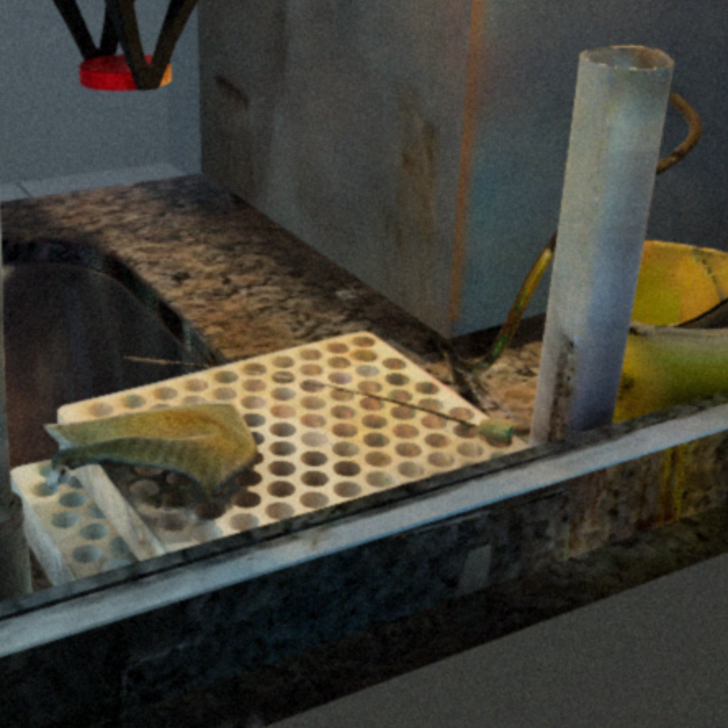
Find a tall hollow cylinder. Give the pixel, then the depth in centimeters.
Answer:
[619, 154], 48.5 centimeters

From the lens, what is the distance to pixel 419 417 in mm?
569

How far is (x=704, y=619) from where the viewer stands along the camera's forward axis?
591 mm

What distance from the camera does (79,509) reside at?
1.737ft

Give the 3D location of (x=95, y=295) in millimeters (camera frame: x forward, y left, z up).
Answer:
(881, 201, 51)

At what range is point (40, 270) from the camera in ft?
2.90

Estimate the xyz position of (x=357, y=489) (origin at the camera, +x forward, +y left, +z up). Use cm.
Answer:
(51.7, 0.3, -5.5)

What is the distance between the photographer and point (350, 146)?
761 mm

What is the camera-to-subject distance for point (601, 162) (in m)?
0.49

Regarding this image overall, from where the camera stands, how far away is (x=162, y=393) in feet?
1.91

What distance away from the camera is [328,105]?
774mm
